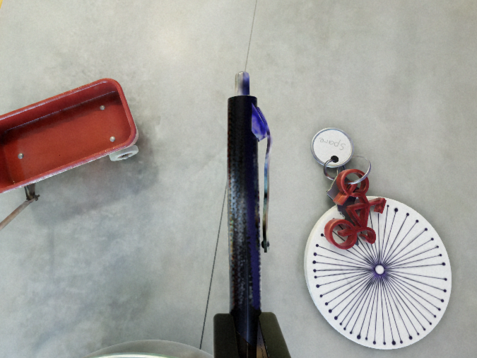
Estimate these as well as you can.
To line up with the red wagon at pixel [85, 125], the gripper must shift left.
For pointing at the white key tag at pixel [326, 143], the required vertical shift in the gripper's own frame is up.
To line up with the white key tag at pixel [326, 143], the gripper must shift right.
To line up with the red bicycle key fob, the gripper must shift right.
